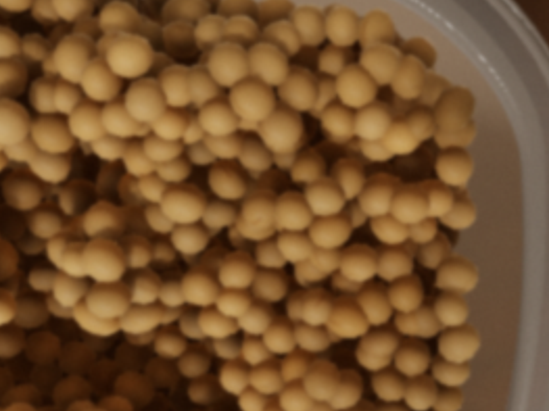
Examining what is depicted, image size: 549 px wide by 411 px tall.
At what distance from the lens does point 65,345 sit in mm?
181

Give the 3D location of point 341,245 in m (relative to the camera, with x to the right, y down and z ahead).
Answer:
(0.012, 0.007, 0.157)

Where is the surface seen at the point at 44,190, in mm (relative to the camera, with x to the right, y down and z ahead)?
(-43, -3, 180)

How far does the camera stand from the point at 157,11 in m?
0.164

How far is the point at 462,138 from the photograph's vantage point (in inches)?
5.90

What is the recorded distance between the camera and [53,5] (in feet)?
0.521

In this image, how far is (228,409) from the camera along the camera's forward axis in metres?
0.177

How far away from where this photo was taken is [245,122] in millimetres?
153

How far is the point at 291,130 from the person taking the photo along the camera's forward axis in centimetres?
14.8

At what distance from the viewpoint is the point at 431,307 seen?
0.156 metres

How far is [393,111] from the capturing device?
15.0cm
